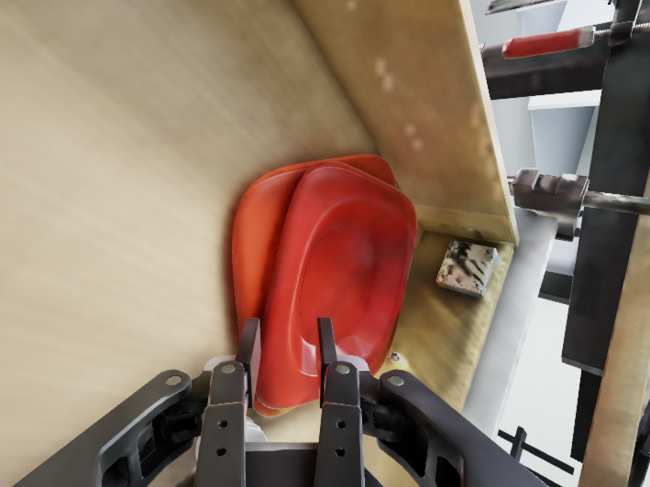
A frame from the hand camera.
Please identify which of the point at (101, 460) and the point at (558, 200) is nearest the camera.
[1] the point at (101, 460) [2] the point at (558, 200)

1

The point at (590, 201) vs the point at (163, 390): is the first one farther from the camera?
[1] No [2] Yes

2

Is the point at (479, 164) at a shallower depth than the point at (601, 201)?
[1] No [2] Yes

2

